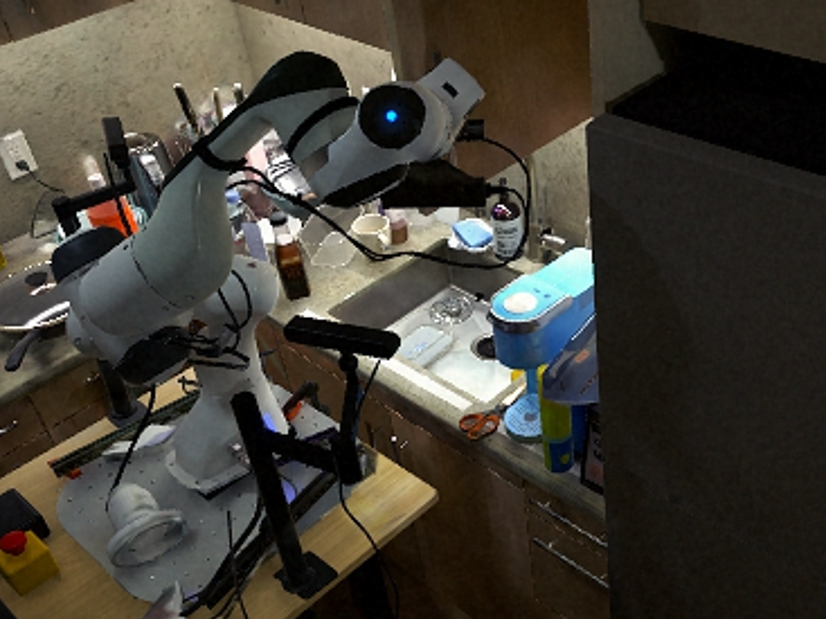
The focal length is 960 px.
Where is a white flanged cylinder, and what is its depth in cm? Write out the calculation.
Position in the image: (142, 530)
Edge pixels: (112, 525), (188, 525)
Span in pixels = 188 - 112 = 76 px
Real span: about 12.1 cm
Distance = focal length * real span / span in pixels = 960 * 12.1 / 76 = 152.8 cm
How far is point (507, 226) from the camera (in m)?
2.320
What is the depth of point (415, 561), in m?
2.524
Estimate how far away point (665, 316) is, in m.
1.148
